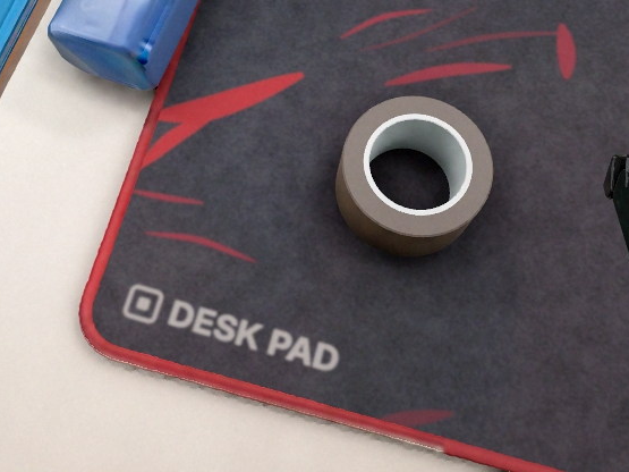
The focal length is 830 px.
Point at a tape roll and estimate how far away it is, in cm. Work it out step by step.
Location: (399, 116)
Opposite edges: (360, 238), (461, 112)
Apparent size = sqrt((461 - 360)^2 + (238 - 112)^2) = 161 px
True size: about 5.3 cm
Distance from the camera = focal length * true size / apparent size = 830 * 5.3 / 161 = 27.3 cm
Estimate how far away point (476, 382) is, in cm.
27.1
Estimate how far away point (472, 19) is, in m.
0.32
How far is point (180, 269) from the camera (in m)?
0.28
